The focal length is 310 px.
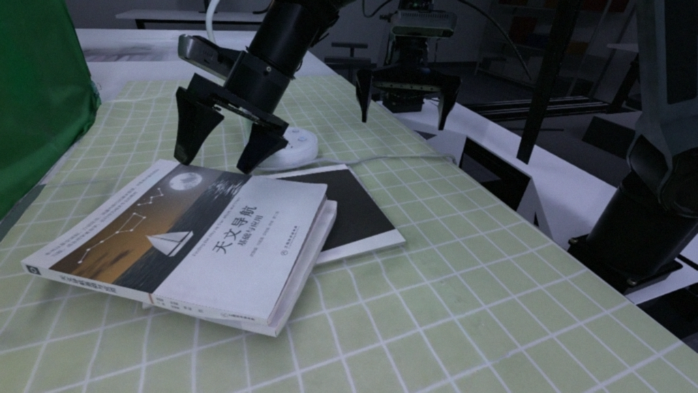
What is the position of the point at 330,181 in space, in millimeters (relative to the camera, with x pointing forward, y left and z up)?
(488, 30, 23)

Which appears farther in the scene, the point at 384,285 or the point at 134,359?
the point at 384,285

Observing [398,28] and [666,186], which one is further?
[398,28]

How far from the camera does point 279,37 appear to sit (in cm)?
33.0

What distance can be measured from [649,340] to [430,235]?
0.746ft

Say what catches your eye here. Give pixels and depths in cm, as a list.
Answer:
- white book (175,220): 33.5 cm

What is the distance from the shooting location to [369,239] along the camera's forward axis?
0.38 meters

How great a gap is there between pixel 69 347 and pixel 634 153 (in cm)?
58.9

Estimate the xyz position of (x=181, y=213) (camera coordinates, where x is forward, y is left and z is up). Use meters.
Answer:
(0.344, 0.187, -0.019)

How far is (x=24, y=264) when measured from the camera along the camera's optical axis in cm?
27.9

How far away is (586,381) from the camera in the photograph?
258 mm

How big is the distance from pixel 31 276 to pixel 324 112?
61.2 cm

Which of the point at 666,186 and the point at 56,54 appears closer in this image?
the point at 666,186

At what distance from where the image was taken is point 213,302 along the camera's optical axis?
0.837 feet

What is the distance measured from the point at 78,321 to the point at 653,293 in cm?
61.6

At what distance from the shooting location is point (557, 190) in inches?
21.42

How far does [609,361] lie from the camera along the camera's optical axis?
27.3cm

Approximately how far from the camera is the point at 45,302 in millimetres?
293
